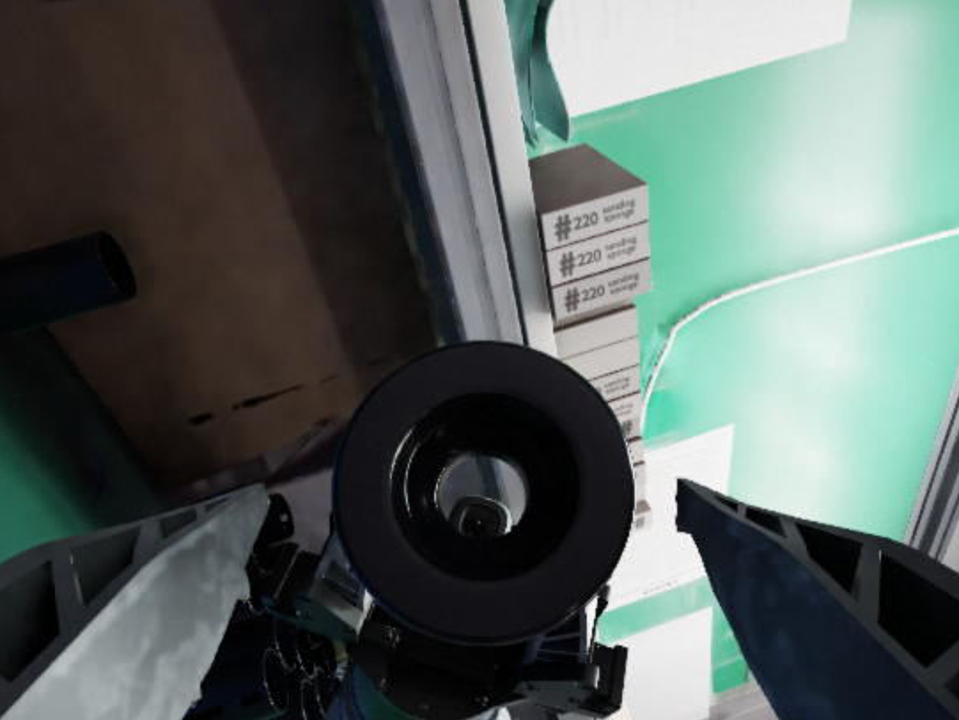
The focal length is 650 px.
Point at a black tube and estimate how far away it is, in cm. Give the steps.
Position in the image: (78, 281)
Endpoints: (22, 250), (44, 324)
Span in pixels = sqrt((44 - 22)^2 + (324 - 250)^2) = 77 px
Actual span: about 5.2 cm
Depth = focal length * actual span / span in pixels = 650 * 5.2 / 77 = 43.9 cm
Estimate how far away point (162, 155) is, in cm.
52.3
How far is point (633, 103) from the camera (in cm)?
56.9
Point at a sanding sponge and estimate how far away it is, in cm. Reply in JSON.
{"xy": [580, 210], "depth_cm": 38.0}
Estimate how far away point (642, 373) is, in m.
0.749
